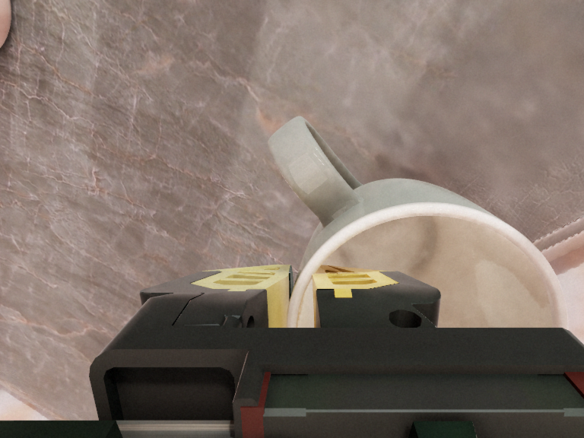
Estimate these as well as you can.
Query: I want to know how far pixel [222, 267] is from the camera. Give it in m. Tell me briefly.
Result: Somewhere near 0.300 m.
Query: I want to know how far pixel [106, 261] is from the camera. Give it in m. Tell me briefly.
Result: Somewhere near 0.320 m.
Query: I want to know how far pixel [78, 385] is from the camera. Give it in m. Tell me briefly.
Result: Somewhere near 0.413 m.
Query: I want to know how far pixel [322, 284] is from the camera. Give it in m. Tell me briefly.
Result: Somewhere near 0.086 m.
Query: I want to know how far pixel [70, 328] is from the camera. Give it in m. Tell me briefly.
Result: Somewhere near 0.370 m.
